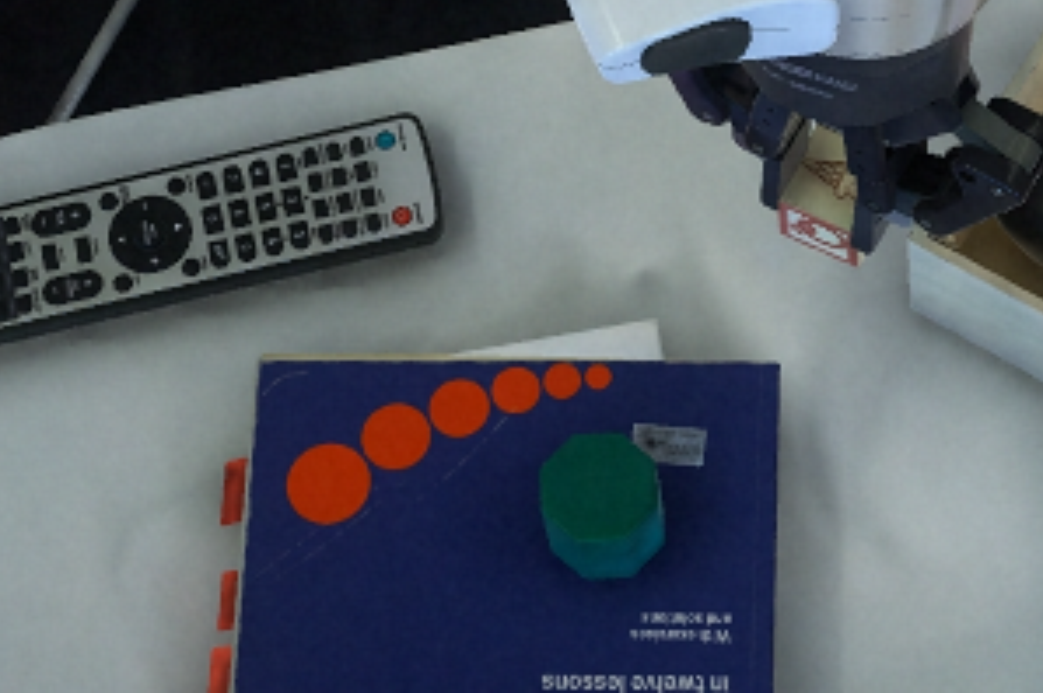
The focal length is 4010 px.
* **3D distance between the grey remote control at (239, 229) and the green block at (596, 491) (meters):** 0.2
